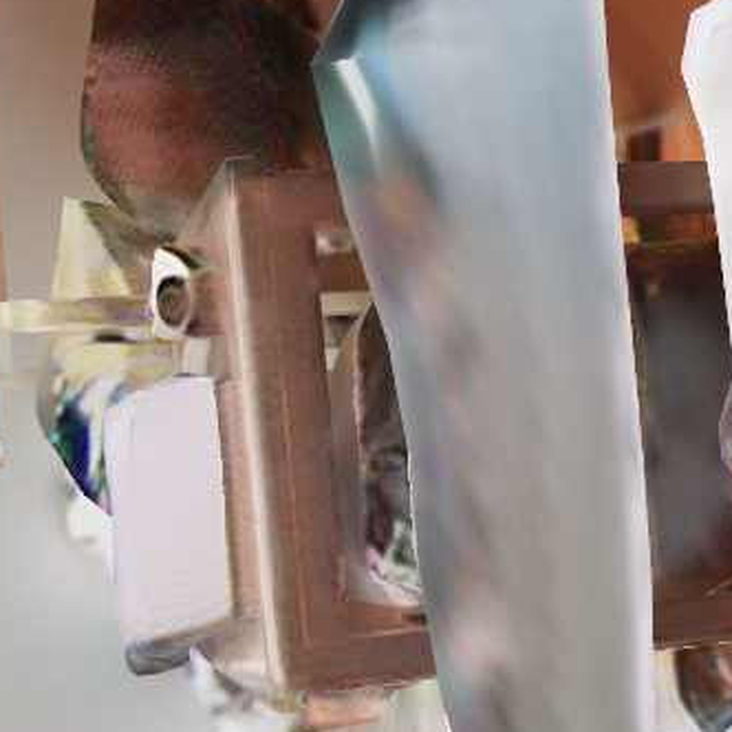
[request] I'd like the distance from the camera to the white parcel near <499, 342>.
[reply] Somewhere near 17.5 cm.
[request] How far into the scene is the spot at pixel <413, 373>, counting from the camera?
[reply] Approximately 18.0 cm.
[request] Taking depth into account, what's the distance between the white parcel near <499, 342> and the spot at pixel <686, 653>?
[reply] They're about 131.9 cm apart.
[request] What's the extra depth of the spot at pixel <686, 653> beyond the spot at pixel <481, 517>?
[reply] The spot at pixel <686, 653> sits 124.8 cm further back.
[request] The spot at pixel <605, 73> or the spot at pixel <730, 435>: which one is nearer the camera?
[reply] Closer: the spot at pixel <605, 73>
